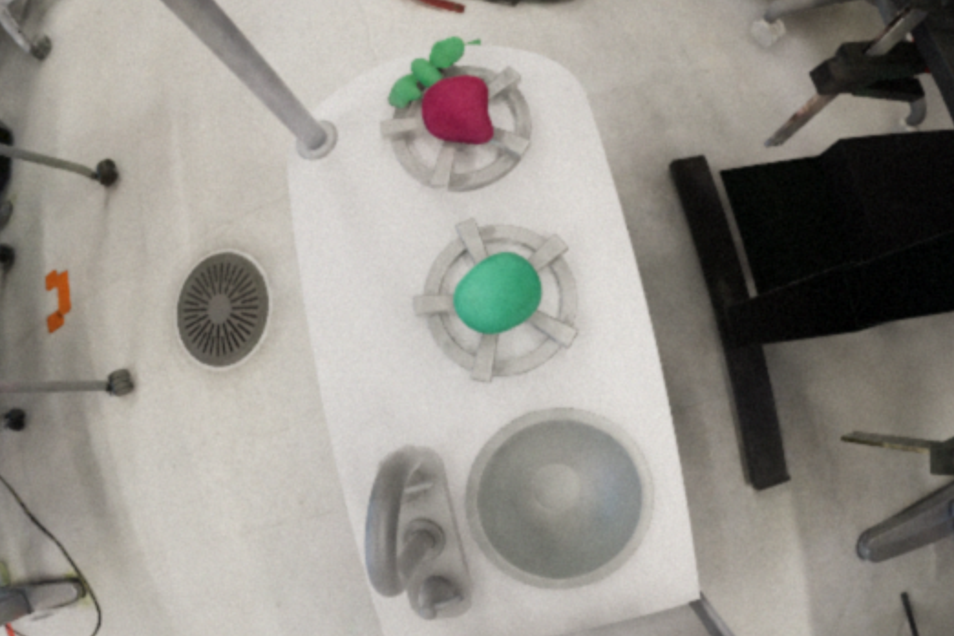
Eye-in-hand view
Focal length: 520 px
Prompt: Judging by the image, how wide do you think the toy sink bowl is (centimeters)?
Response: 16.6

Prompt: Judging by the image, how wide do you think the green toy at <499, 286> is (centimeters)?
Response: 6.8

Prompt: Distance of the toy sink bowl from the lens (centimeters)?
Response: 50.0

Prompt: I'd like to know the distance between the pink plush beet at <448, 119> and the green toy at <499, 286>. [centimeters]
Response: 15.6

